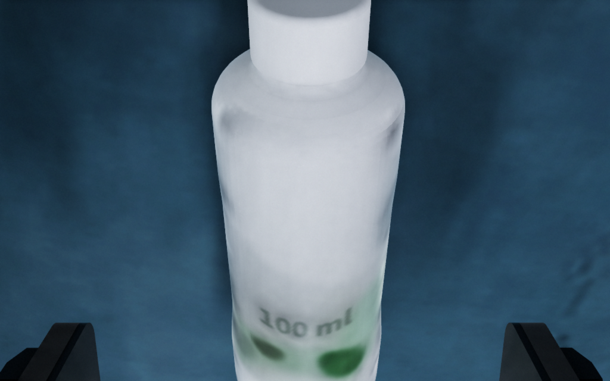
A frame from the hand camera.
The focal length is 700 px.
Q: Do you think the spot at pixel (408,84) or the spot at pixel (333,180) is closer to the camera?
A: That's the spot at pixel (333,180).
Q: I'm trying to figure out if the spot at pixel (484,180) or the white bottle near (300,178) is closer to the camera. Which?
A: The closer one is the white bottle near (300,178).
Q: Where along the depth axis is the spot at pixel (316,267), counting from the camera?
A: Around 13.9 centimetres.
